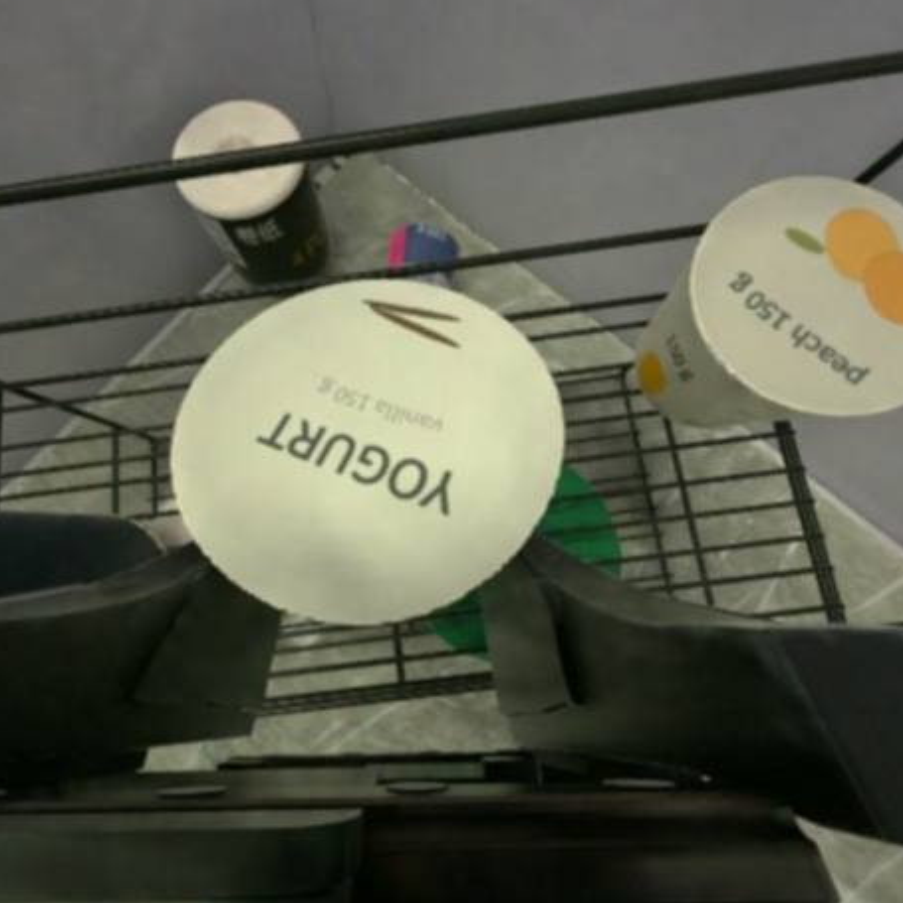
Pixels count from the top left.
Query: Is the width of the white vanilla yogurt cup at [401, 467] above 20 cm?
[A] Yes
[B] No
Result: B
Query: I'd like the distance from the camera to the white vanilla yogurt cup at [401, 467].
[A] 8.9 cm
[B] 5.8 cm
[C] 3.9 cm
Result: A
